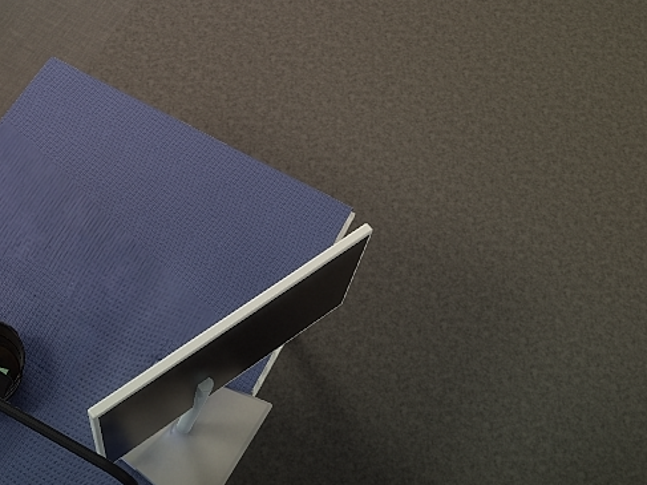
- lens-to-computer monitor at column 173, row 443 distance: 2.0 m
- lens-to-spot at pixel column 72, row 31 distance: 3.3 m
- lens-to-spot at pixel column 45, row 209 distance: 2.2 m
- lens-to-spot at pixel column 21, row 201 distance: 2.2 m
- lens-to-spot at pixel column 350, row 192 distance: 3.2 m
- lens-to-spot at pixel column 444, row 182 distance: 3.2 m
